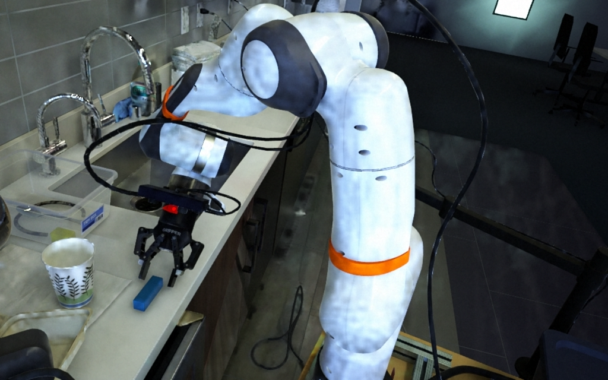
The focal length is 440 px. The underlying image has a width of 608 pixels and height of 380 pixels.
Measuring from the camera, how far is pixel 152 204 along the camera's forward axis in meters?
1.489

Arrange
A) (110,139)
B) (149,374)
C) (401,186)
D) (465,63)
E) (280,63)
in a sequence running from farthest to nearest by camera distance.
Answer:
(110,139) > (149,374) > (401,186) > (280,63) > (465,63)

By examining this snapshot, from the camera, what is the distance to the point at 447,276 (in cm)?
246.3

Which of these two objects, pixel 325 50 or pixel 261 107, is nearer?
pixel 325 50

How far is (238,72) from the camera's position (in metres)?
0.637

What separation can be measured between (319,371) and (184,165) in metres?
0.455

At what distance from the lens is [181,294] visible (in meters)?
0.909

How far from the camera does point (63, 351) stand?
0.726 m

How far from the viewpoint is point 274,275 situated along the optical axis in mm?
2266

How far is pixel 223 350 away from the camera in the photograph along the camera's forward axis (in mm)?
1521

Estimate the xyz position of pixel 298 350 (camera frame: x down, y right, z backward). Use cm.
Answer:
(68.8, -2.4, -188.8)

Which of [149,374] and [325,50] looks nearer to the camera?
[325,50]

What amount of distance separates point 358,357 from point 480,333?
5.595 ft

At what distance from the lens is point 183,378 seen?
0.865 metres

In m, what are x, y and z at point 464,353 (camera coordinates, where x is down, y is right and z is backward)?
(0.747, 0.734, -2.005)

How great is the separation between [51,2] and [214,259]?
81.8 centimetres

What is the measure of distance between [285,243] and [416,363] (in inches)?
62.74
